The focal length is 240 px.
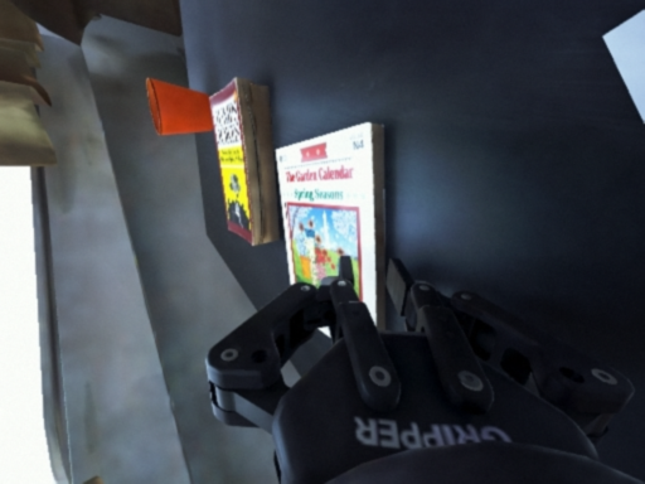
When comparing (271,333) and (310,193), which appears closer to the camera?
(271,333)

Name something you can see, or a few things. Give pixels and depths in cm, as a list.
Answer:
- book [233, 143]: 28.8 cm
- orange cup [174, 119]: 36.1 cm

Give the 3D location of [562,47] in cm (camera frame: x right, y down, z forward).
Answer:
(9.3, -7.5, 9.2)

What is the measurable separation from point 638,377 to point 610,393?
0.050 meters

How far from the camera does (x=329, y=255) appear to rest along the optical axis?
21.7cm

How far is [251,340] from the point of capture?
8.3 cm

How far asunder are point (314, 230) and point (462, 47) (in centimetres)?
15.9

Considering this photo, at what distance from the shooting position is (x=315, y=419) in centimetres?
6.2

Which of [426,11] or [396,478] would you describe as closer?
[396,478]

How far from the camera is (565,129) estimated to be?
0.096m

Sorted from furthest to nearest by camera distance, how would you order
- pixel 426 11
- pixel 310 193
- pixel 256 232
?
pixel 256 232
pixel 310 193
pixel 426 11

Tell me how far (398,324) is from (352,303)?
10.7 cm

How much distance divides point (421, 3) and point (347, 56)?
2.22 inches

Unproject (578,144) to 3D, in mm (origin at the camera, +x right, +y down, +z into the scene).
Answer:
(101, -39, 94)

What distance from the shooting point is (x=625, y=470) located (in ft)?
0.341

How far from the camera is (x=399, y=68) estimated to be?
0.469ft

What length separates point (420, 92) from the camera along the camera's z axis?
13.7 cm

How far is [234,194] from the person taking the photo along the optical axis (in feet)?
1.061
